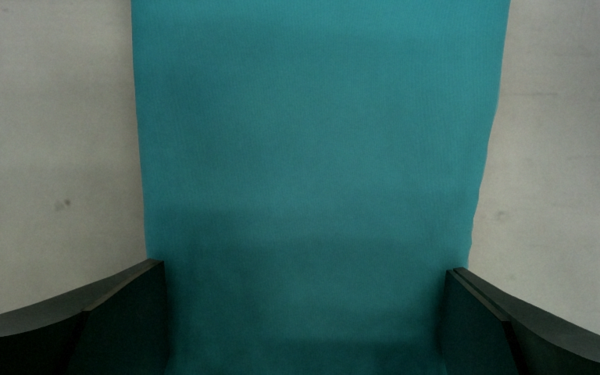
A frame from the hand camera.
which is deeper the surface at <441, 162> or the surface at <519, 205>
The surface at <519, 205>
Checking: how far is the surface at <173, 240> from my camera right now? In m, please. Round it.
0.13 m
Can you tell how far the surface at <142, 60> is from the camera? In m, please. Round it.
0.12 m
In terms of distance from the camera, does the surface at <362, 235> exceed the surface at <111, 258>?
No
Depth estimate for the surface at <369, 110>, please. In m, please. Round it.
0.12 m
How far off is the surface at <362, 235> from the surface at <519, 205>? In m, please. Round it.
0.08 m
